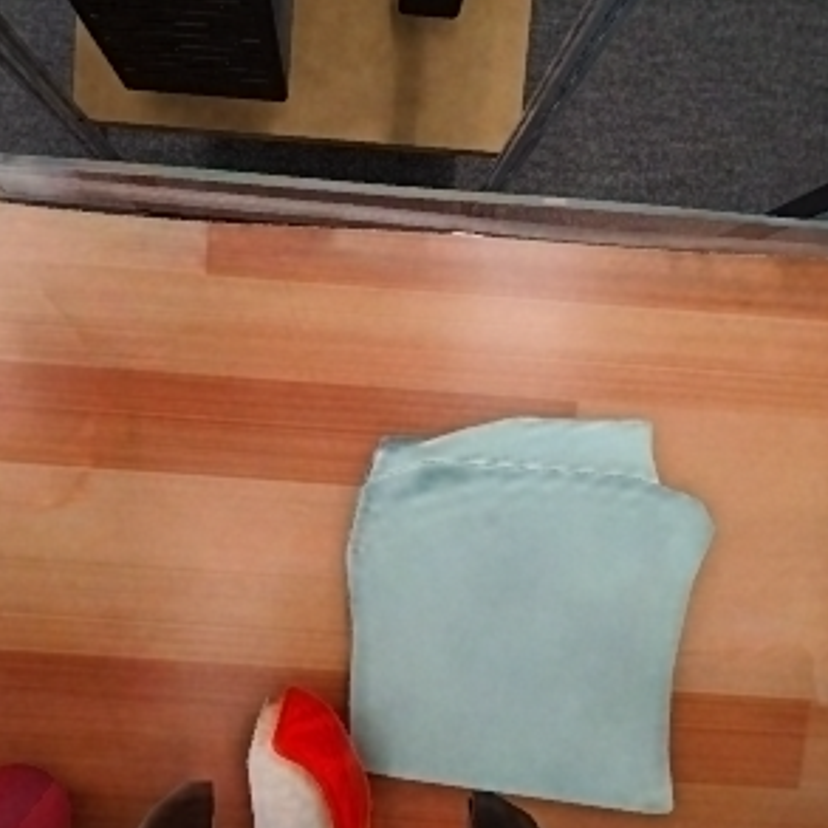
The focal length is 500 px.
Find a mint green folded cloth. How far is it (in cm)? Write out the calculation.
Pixel: (558, 521)
Endpoints: (348, 574), (683, 621)
Apparent size = √((683 - 348)² + (621 - 574)²) = 338 px
Real size ≈ 10.3 cm
Distance = focal length · real size / apparent size = 500 · 10.3 / 338 = 15.2 cm
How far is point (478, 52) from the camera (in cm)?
48.2
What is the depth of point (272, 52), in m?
0.414
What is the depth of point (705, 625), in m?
0.156
